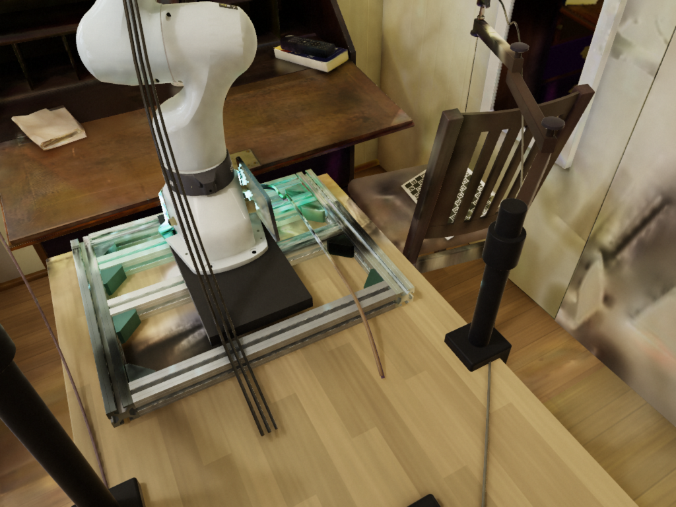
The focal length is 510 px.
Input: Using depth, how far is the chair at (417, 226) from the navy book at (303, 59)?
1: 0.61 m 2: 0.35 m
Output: 1
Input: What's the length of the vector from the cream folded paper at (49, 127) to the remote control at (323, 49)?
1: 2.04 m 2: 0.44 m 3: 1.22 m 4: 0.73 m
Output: 4
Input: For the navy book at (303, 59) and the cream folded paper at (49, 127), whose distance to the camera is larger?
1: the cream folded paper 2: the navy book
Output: 2
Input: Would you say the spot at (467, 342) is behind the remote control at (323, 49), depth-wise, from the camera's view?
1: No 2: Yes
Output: 1
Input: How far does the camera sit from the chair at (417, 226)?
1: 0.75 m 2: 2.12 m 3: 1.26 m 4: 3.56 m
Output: 3
